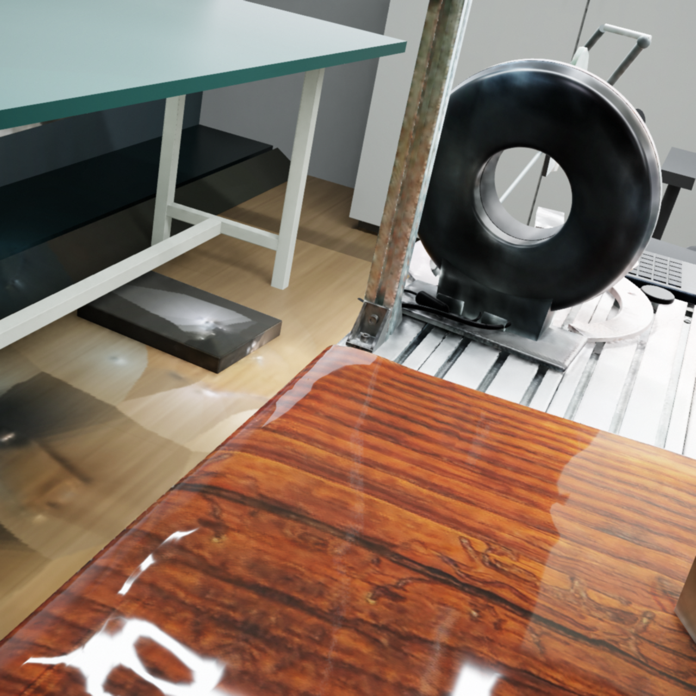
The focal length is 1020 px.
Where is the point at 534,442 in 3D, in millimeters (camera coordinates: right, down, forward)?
(154, 78, 842)

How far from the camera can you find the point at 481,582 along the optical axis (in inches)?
26.02

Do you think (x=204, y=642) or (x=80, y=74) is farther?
(x=80, y=74)

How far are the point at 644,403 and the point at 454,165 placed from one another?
11.45 inches

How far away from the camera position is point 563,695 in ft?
1.906

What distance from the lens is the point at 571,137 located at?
0.938 metres

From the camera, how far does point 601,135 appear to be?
0.927m

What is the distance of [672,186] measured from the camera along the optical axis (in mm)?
2138

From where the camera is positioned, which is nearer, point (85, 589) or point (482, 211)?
point (85, 589)

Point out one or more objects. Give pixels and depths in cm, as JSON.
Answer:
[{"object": "black case", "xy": [168, 320], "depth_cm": 251.2}]

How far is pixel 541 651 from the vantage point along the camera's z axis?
61.1cm

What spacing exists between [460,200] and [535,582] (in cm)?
44.8

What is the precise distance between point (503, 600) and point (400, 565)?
6.9 centimetres

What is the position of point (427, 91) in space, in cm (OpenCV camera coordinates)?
(6.9, -22.2, 88.0)

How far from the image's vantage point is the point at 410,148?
0.902m

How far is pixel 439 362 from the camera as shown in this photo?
950 millimetres

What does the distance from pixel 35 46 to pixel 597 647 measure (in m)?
1.538

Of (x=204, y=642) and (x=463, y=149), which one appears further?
(x=463, y=149)
